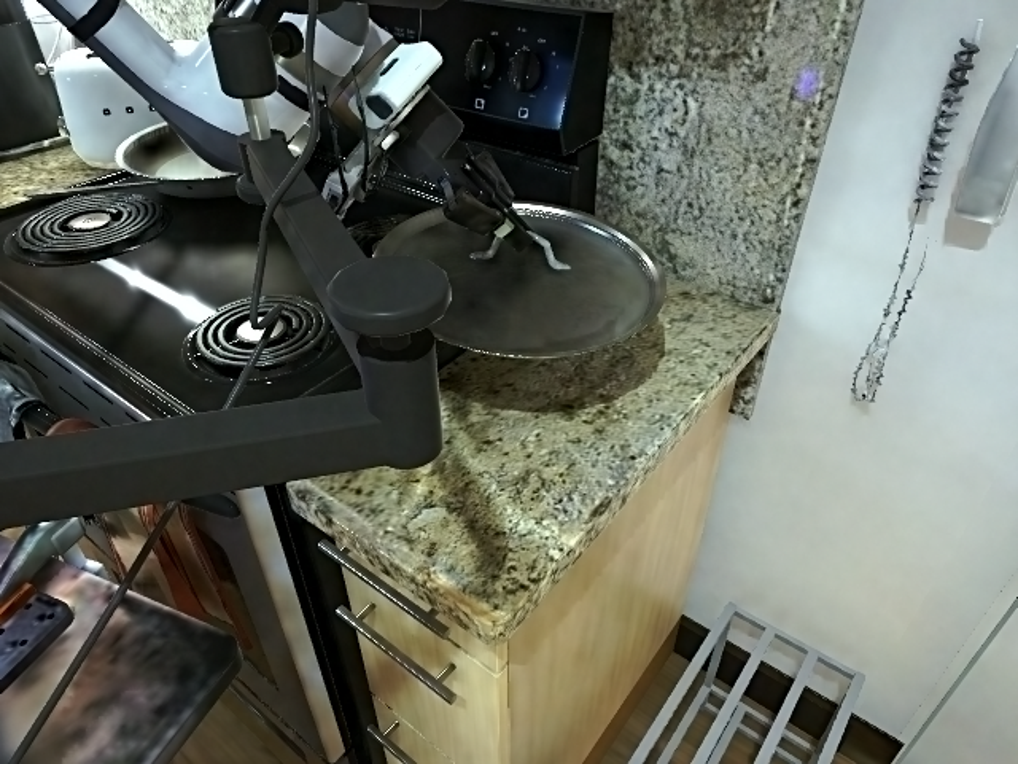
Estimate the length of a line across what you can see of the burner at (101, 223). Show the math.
Physical size ≈ 19.8 cm
Edges: (19, 226), (158, 221)
Size in pixels = √((158 - 19)² + (226 - 221)²) = 139 px
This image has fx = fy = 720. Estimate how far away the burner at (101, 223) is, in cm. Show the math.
Distance from the camera = focal length × physical size / size in pixels = 720 × 19.8 / 139 = 102.6 cm
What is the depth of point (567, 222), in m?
0.886
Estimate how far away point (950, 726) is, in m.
1.171
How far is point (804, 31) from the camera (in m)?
0.788
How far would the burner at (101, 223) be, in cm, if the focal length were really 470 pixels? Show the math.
Distance from the camera = focal length × physical size / size in pixels = 470 × 19.8 / 139 = 66.9 cm
